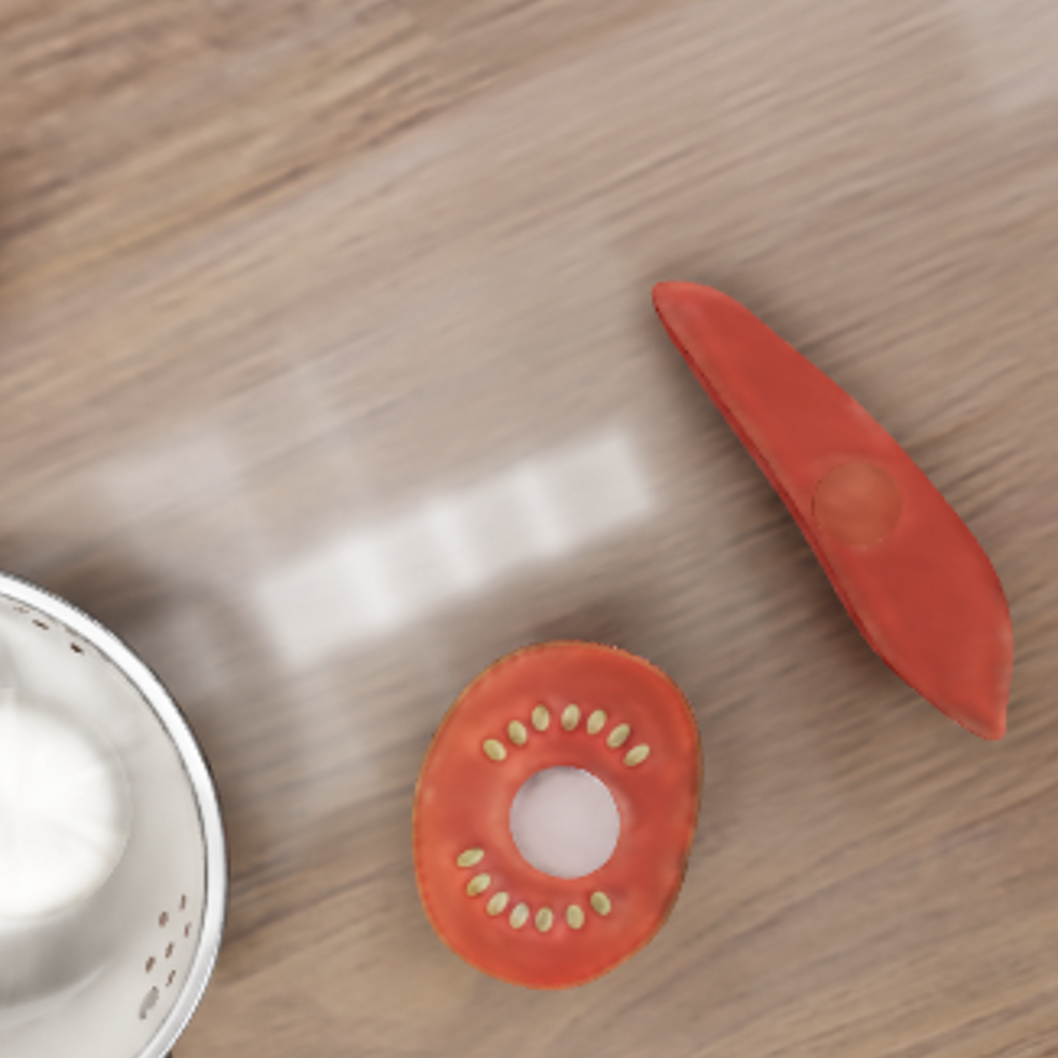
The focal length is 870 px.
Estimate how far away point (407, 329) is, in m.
0.17
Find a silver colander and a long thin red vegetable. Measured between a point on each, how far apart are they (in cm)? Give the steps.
Silver colander: at (24, 832), depth ≈ 16.8 cm
Long thin red vegetable: at (952, 615), depth ≈ 15.3 cm
Difference in the image plane ≈ 17.7 cm
Depth difference = 16.8 - 15.3 = 1.5 cm
Total distance = √(difference in the image plane² + depth difference²) = √(17.7² + 1.5²) = 17.8 cm
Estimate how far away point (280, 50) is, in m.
0.16
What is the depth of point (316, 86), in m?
0.16
